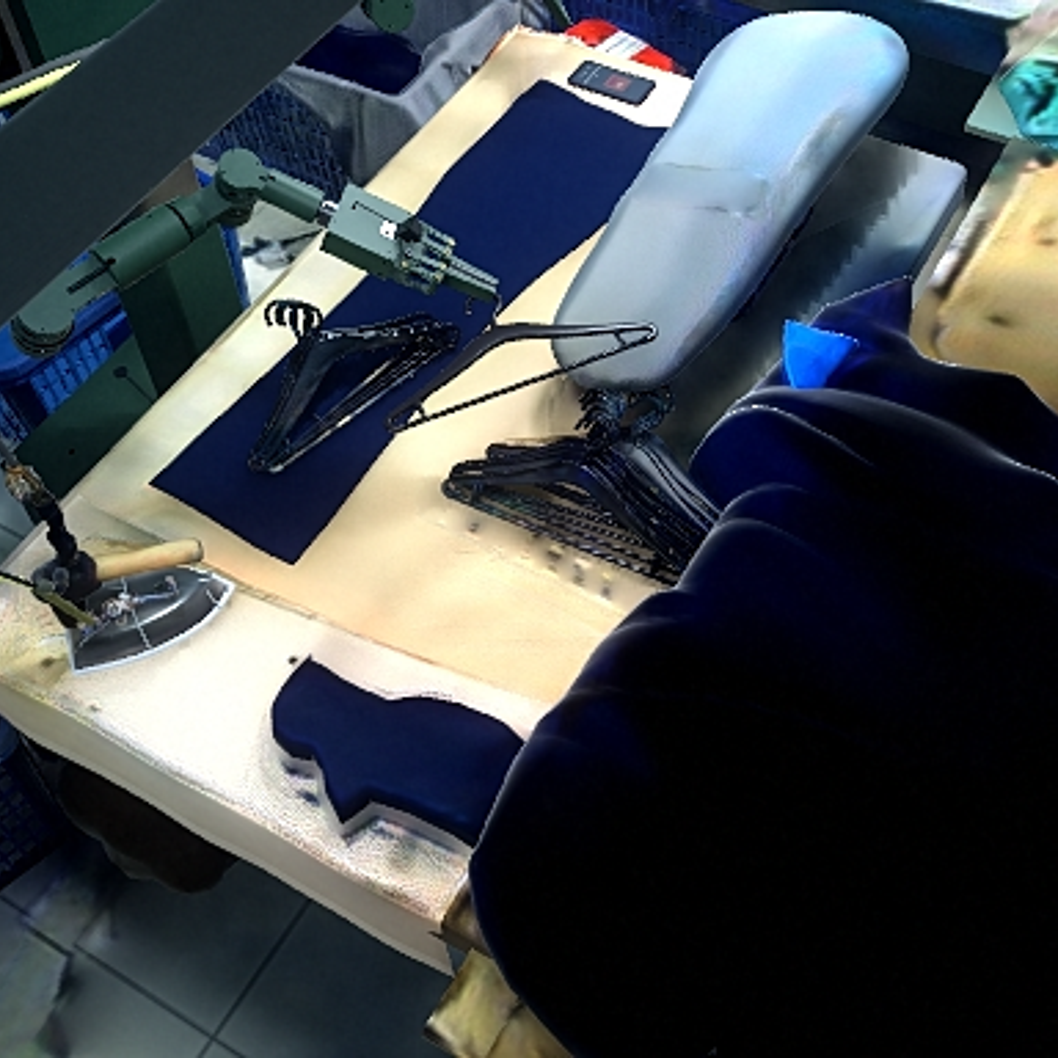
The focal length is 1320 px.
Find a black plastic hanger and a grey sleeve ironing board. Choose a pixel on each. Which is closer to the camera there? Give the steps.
Black plastic hanger: at (519, 332), depth ≈ 171.3 cm
Grey sleeve ironing board: at (786, 128), depth ≈ 200.4 cm
Depths: 171.3 < 200.4
Closer: black plastic hanger
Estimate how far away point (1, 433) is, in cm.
295.1
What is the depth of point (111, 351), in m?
2.691
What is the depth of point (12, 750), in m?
2.090
